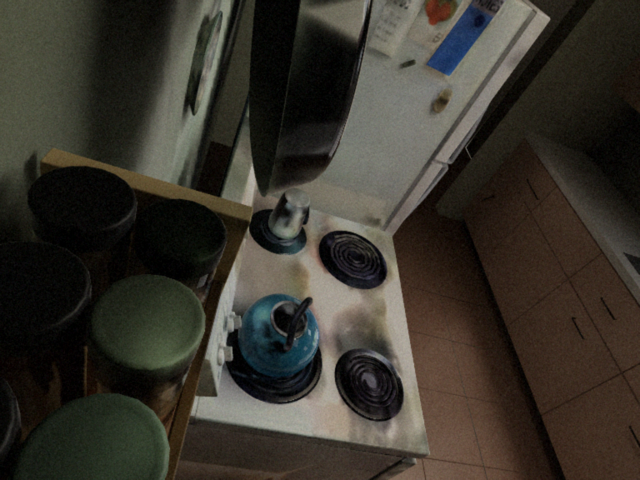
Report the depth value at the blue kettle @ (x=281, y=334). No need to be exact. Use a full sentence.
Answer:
The blue kettle @ (x=281, y=334) is at a depth of 0.89 m.
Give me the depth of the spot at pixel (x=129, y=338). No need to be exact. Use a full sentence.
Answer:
In camera coordinates, the spot at pixel (x=129, y=338) has a depth of 0.14 m.
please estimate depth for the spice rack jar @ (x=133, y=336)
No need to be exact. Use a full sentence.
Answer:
The range from the camera to the spice rack jar @ (x=133, y=336) is 0.14 m.
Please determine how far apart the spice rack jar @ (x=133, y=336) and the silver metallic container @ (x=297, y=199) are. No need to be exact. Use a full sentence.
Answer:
Going straight from the spice rack jar @ (x=133, y=336) to the silver metallic container @ (x=297, y=199) covers 1.06 m.
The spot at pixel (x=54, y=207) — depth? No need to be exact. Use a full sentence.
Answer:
The distance from the camera to the spot at pixel (x=54, y=207) is 0.17 m.
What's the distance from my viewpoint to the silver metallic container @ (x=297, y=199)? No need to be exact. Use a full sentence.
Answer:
The scene depth at the silver metallic container @ (x=297, y=199) is 1.19 m.
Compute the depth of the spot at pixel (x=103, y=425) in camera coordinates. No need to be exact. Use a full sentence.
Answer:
Looking through the camera, the spot at pixel (x=103, y=425) is about 0.12 m away.
